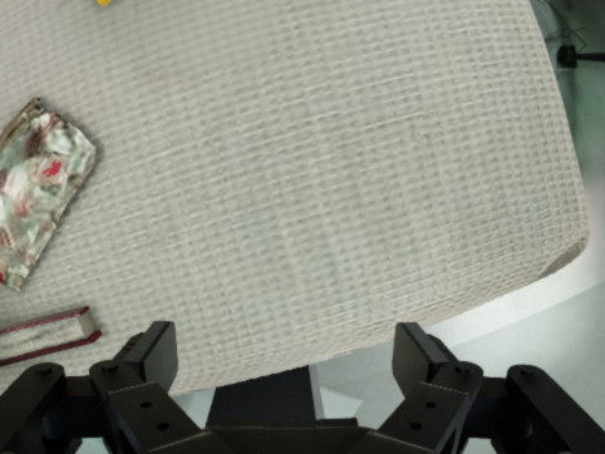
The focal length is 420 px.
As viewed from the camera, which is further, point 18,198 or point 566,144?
point 566,144

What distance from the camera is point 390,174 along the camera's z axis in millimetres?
329

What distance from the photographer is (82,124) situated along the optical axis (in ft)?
1.01

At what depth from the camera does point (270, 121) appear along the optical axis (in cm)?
31.8

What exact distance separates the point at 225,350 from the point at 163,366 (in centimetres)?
22.3

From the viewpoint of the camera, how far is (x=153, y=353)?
11.9 centimetres

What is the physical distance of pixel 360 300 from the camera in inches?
13.47

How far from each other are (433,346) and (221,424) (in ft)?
0.23

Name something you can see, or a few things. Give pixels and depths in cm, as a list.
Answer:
- packet (15, 192): 28.8 cm

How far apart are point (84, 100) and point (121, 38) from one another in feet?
0.20

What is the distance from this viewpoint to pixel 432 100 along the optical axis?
322 mm

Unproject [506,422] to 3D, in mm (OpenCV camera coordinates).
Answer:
(57, 54, 98)

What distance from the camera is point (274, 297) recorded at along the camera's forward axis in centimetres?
33.8

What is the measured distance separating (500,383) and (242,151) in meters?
0.26

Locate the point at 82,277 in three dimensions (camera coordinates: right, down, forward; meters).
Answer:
(-0.190, 0.044, 0.327)

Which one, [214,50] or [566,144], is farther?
[566,144]

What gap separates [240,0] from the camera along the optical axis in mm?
302

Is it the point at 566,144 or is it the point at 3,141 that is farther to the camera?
the point at 566,144
